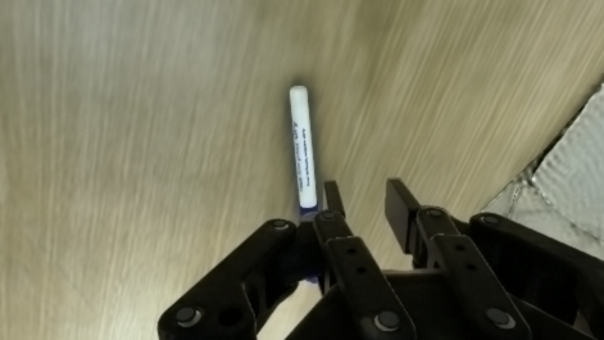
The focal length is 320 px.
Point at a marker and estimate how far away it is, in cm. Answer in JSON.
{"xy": [305, 175], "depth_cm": 20.3}
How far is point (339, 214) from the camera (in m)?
0.126
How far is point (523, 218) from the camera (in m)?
0.243
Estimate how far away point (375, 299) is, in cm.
7.8
